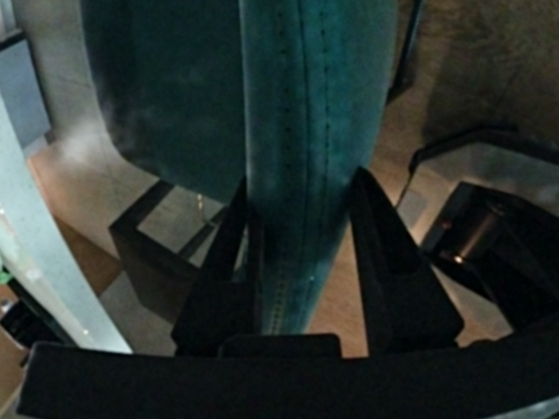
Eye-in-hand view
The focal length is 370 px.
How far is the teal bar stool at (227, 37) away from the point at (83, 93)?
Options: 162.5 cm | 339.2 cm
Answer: 162.5 cm
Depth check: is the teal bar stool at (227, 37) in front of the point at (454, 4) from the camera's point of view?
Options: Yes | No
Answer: Yes
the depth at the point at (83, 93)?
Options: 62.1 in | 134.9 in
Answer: 62.1 in
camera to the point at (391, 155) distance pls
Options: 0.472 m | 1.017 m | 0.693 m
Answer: 1.017 m
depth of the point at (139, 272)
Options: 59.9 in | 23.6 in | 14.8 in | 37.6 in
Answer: 37.6 in
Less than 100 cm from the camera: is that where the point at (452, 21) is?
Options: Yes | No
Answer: Yes
